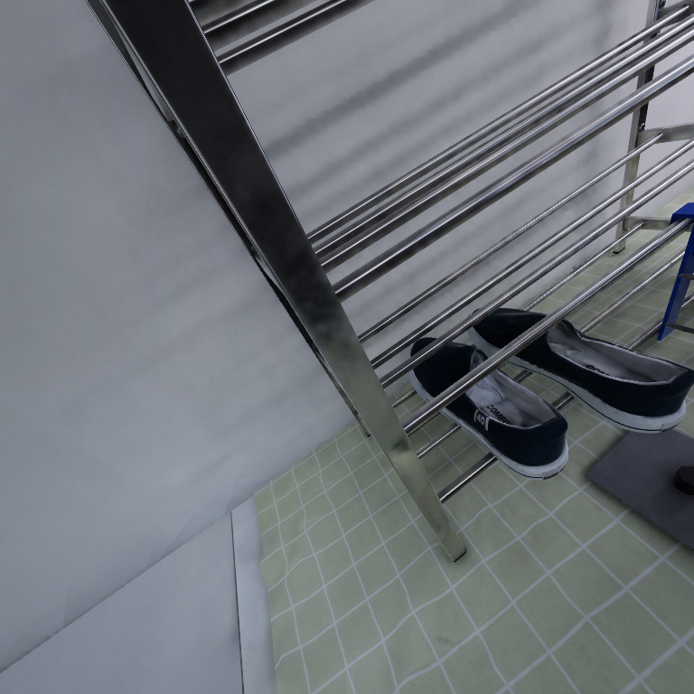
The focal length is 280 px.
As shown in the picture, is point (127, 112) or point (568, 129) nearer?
point (127, 112)

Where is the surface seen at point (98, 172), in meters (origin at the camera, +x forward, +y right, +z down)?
(0.274, -0.240, -0.169)

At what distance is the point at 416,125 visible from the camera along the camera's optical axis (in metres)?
0.365

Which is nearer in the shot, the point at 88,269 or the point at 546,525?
the point at 88,269

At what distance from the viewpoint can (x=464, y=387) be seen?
25.3 cm

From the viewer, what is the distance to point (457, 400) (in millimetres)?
349

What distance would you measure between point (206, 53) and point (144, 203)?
284 millimetres

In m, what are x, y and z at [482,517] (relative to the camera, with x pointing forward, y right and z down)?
(0.356, 0.169, 0.213)

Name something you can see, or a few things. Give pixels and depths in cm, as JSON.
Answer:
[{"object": "silver metal shoe rack", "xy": [197, 83], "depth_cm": 8.3}, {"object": "navy canvas shoe", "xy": [493, 407], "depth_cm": 35.6}]

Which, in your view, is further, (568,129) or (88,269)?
(568,129)

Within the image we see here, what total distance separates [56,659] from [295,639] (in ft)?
1.445

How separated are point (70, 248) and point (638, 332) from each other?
762 millimetres

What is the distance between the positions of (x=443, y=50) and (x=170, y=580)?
85.9 centimetres

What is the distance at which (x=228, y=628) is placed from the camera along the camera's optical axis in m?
0.385

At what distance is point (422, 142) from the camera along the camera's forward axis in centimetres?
37.8

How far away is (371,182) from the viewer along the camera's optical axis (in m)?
0.375

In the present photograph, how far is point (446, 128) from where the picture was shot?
15.04 inches

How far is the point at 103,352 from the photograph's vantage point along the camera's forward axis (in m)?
0.342
